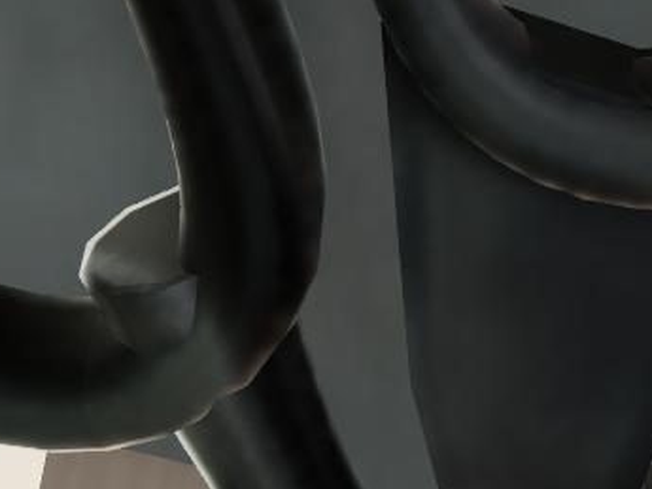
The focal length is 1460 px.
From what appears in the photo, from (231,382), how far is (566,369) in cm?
2.0

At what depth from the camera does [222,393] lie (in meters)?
0.081

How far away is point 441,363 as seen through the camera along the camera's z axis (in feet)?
0.279

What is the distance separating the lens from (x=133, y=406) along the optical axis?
81 millimetres

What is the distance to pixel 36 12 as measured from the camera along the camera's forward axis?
0.156 meters

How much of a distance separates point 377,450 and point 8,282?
0.049 meters

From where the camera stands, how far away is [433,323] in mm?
83

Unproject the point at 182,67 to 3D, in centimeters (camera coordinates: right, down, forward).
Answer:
(-0.7, -0.8, 6.9)

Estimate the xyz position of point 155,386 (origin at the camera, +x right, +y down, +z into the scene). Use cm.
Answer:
(-0.9, 0.8, 8.0)

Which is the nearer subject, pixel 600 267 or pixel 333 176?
pixel 600 267

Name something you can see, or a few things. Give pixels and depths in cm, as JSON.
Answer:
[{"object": "black handled scissors", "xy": [547, 321], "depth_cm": 8.3}]

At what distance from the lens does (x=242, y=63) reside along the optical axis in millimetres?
70

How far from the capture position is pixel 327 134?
0.527 feet

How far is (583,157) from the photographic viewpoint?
0.075 meters

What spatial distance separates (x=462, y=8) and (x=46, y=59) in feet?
0.311
